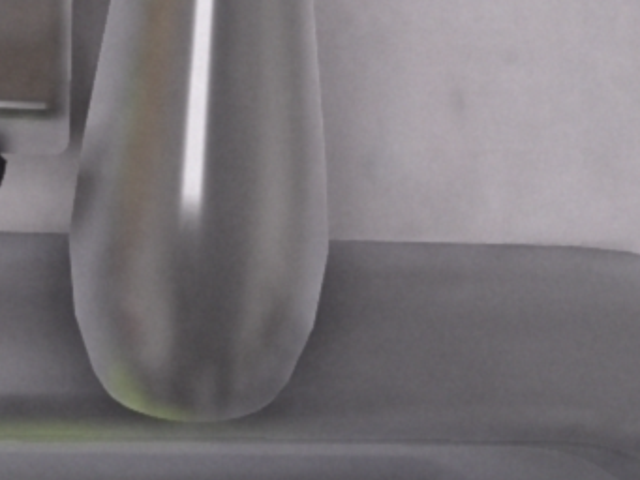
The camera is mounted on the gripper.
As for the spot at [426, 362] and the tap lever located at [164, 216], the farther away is the spot at [426, 362].
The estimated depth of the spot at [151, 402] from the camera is 99 mm.
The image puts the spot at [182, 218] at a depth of 93 mm.
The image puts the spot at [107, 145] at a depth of 94 mm.
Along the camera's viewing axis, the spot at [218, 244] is 94 mm out.
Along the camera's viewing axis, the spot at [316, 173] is 97 mm out.
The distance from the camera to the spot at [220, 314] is 95 mm.
